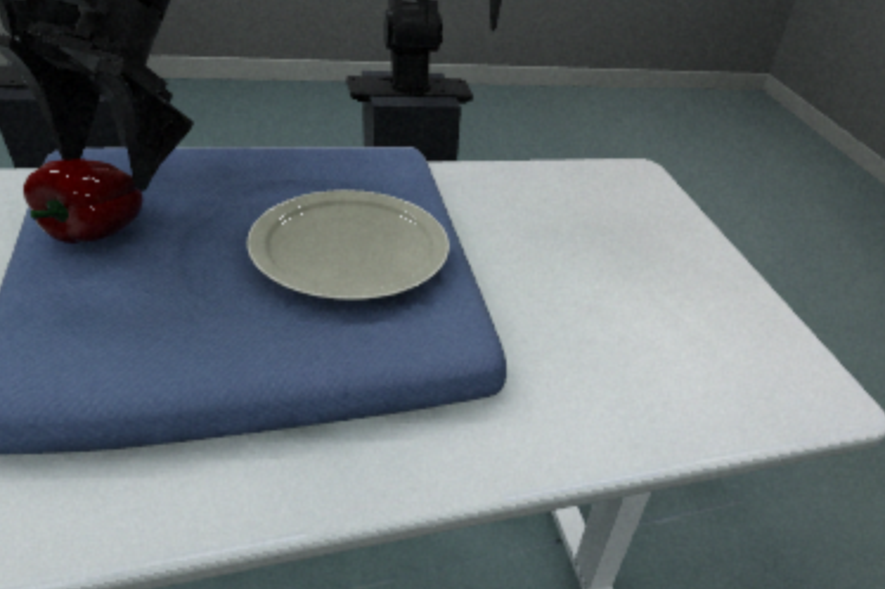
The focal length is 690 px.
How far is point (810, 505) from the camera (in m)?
1.582
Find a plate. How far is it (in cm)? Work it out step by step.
Location: (301, 230)
Endpoints: (249, 244), (449, 244)
Span in pixels = 449 − 249 = 200 px
True span ≈ 19.3 cm
Distance = focal length × true span / span in pixels = 690 × 19.3 / 200 = 66.6 cm
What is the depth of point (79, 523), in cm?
50.2
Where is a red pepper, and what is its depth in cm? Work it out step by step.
Location: (112, 202)
Endpoints: (80, 158), (87, 241)
Span in pixels = √((87 − 80)² + (241 − 158)²) = 83 px
True span ≈ 7.6 cm
Distance = focal length × true span / span in pixels = 690 × 7.6 / 83 = 63.2 cm
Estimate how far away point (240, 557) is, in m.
0.505
